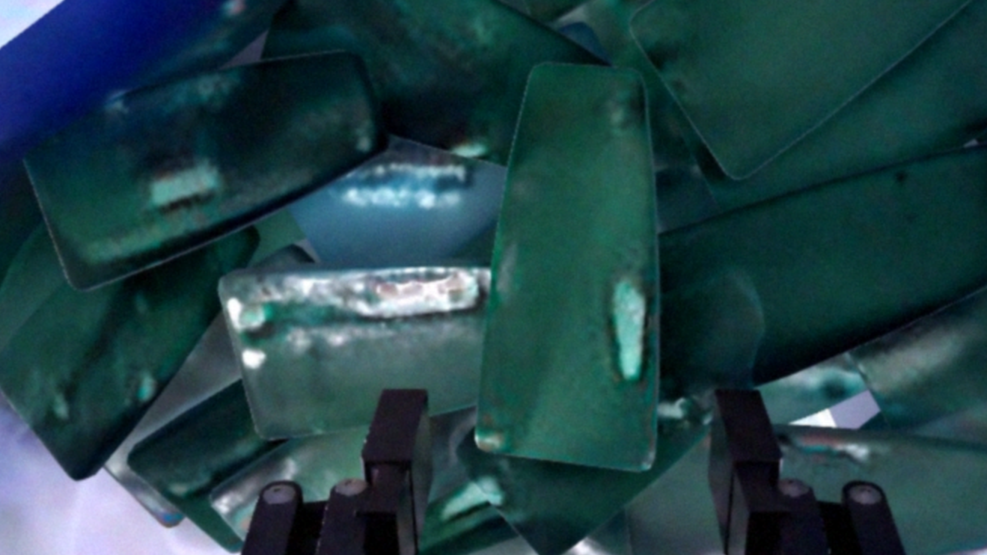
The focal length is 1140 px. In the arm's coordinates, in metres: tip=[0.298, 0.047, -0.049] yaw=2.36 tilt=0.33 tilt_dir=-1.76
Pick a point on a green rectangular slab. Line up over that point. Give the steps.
Green rectangular slab: at (579, 142)
Spot straight below the gripper: (607, 386)
Offset right in the picture ≈ -0.005 m
Offset up in the picture ≈ 0.048 m
Picture right, in the arm's axes = (cos(yaw), sin(yaw)) = (cos(2.36), sin(2.36)) = (-0.710, 0.704)
Picture up, in the arm's axes = (-sin(yaw), cos(yaw)) = (-0.704, -0.710)
Move = offset right * picture right + offset up * picture up = -0.005 * (-0.710, 0.704) + 0.048 * (-0.704, -0.710) = (-0.030, -0.038) m
Goal = tip + move = (0.298, 0.047) + (-0.030, -0.038) = (0.268, 0.009) m
Distance to move = sqrt((-0.030)^2 + (-0.038)^2) = 0.048 m
Lined up before moving (within 0.02 m)? 0.048 >= 0.02, so no
